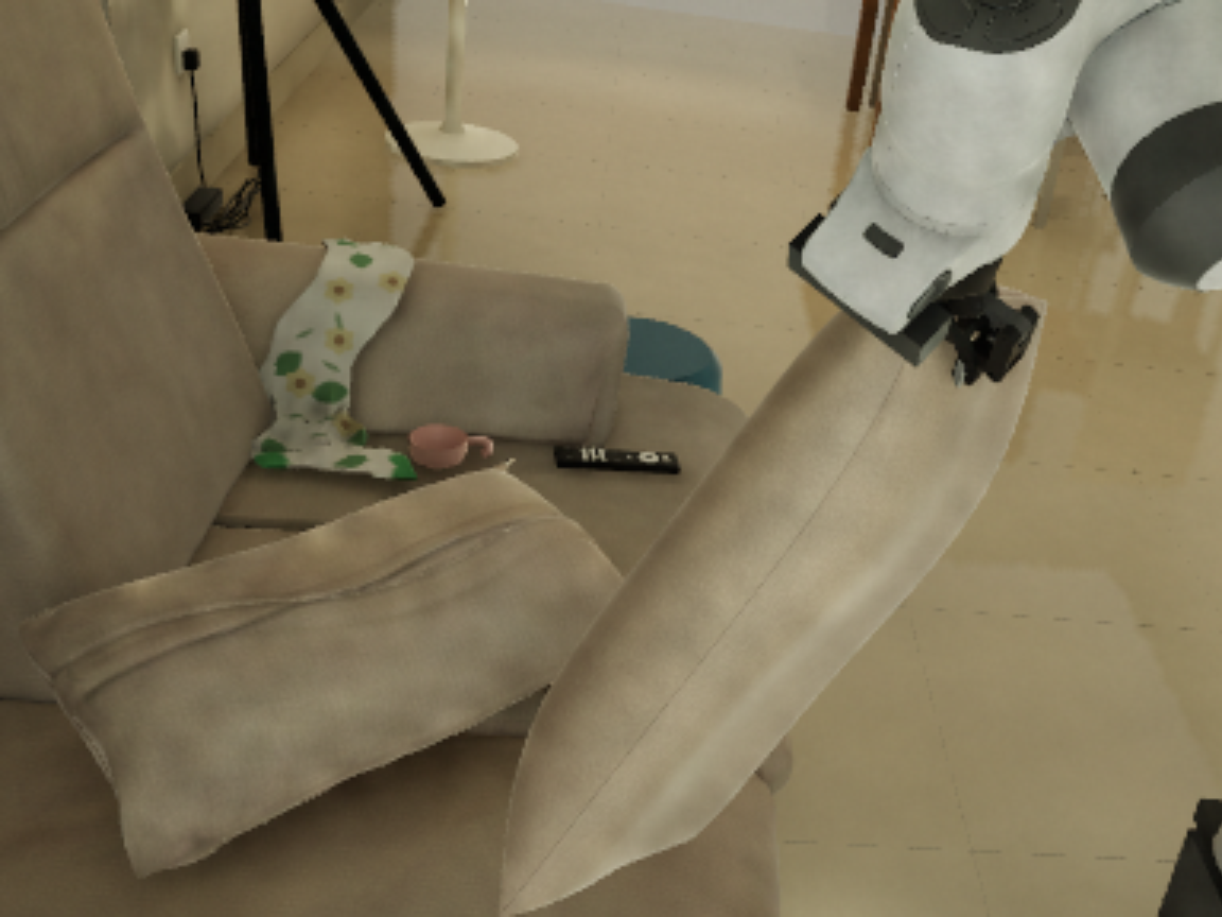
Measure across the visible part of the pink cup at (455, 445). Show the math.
Actual span ≈ 10.0 cm
Edges: (411, 445), (493, 445)
Span in pixels = 493 - 411 = 82 px
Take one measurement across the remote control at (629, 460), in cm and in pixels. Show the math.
Actual span ≈ 15.6 cm
Edges: (553, 456), (677, 463)
Span in pixels = √((677 - 553)² + (463 - 456)²) = 124 px
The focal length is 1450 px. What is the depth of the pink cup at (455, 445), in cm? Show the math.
Depth = focal length × actual span / span in pixels = 1450 × 10.0 / 82 = 176.8 cm
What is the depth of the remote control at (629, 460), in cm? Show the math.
Depth = focal length × actual span / span in pixels = 1450 × 15.6 / 124 = 182.4 cm
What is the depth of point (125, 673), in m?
1.165
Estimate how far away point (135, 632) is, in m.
1.192
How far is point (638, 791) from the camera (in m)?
0.973
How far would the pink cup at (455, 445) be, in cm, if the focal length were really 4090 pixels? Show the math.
Depth = focal length × actual span / span in pixels = 4090 × 10.0 / 82 = 498.8 cm
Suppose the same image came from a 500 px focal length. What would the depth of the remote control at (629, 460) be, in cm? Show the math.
Depth = focal length × actual span / span in pixels = 500 × 15.6 / 124 = 62.9 cm
